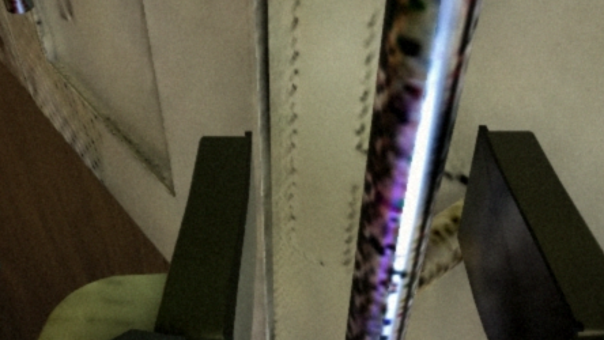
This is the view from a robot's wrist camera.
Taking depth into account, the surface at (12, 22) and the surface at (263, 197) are 281 millimetres apart.
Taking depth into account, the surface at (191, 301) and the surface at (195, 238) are 9 millimetres apart.
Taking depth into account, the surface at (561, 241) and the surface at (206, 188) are 41 millimetres apart.
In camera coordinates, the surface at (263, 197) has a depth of 211 millimetres.
